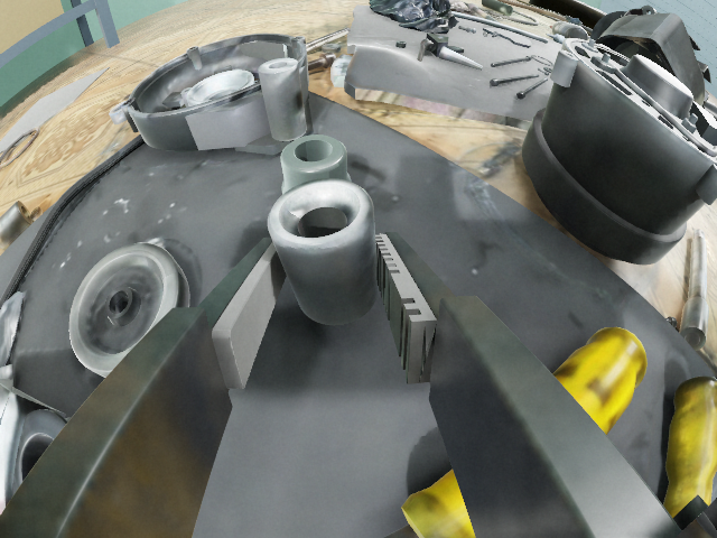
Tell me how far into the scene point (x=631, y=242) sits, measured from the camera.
4.9 inches
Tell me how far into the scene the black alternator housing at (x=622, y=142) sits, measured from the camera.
3.9 inches
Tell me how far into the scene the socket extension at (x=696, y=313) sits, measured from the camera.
4.5 inches
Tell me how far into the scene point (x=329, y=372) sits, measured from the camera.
4.3 inches
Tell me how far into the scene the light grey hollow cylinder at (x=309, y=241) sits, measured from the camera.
2.8 inches
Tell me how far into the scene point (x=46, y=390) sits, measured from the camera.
3.6 inches
